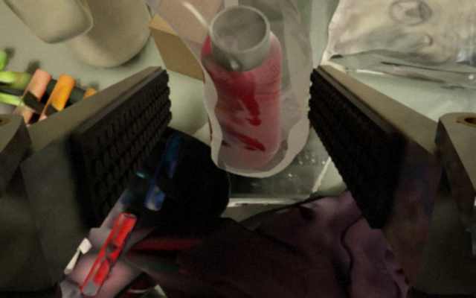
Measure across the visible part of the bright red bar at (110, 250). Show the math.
Real size ≈ 6.1 cm
Endpoints: (87, 294), (130, 213)
Size in the image = √((130 − 87)² + (294 − 213)²) = 92 px
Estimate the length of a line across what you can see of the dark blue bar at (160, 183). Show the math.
Real size ≈ 5.0 cm
Endpoints: (150, 209), (179, 136)
Size in the image = √((179 − 150)² + (209 − 136)²) = 79 px
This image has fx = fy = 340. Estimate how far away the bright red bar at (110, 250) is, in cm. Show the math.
Depth = focal length × real size ÷ size in the image = 340 × 6.1 ÷ 92 = 22.5 cm
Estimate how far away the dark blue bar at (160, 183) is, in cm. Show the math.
Depth = focal length × real size ÷ size in the image = 340 × 5.0 ÷ 79 = 21.5 cm
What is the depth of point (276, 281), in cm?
19.0
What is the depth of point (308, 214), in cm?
23.8
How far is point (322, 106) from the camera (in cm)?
10.7
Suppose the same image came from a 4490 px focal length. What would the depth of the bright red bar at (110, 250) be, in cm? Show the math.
Depth = focal length × real size ÷ size in the image = 4490 × 6.1 ÷ 92 = 297.7 cm
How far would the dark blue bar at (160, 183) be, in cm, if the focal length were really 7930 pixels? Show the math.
Depth = focal length × real size ÷ size in the image = 7930 × 5.0 ÷ 79 = 501.9 cm
